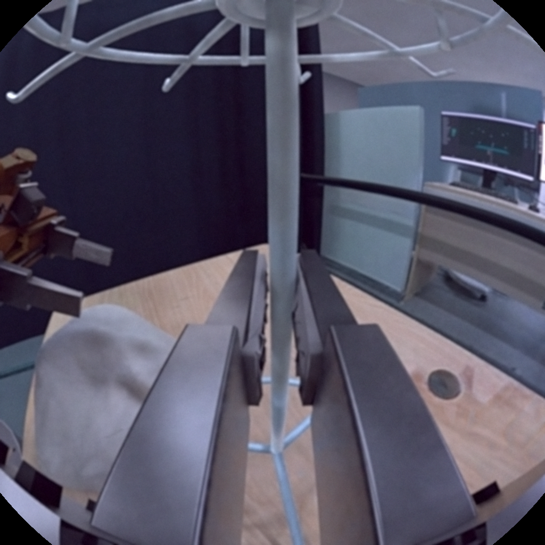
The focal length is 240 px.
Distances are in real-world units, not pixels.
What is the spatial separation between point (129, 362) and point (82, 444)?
0.112 meters

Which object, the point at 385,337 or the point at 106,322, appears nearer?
the point at 385,337

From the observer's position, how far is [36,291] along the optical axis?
0.096 meters

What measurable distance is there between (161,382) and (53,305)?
14.9 cm

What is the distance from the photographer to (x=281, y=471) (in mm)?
95

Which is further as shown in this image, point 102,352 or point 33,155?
point 33,155

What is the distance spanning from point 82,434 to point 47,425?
0.046m

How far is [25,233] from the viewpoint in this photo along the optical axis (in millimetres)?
115

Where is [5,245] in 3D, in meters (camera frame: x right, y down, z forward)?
(-0.190, -0.019, 0.094)

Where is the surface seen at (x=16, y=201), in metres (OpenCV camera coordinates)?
(-0.185, -0.051, 0.098)

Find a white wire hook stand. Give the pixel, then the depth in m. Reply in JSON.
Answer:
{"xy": [282, 19], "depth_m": 0.027}

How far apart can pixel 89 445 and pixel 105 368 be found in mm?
86

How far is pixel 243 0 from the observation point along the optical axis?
26 millimetres

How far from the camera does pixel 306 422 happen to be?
0.409ft

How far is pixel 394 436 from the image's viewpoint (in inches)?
0.62

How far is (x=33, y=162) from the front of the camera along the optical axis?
0.930 ft

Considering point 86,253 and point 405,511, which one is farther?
point 86,253

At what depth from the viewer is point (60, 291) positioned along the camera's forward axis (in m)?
0.105
